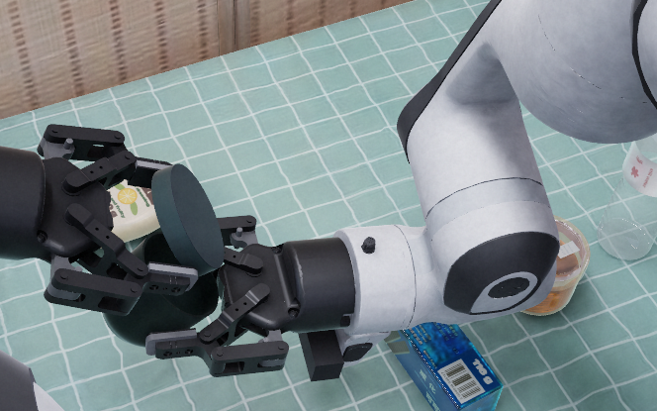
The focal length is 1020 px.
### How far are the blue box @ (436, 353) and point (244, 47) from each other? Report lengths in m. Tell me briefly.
Looks like 0.730 m.

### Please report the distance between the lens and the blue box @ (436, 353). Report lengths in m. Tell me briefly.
Roughly 0.935 m.

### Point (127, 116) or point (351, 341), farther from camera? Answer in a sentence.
Point (127, 116), it's more distant.

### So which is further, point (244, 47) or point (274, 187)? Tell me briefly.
point (244, 47)

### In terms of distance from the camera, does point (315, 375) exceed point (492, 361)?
no

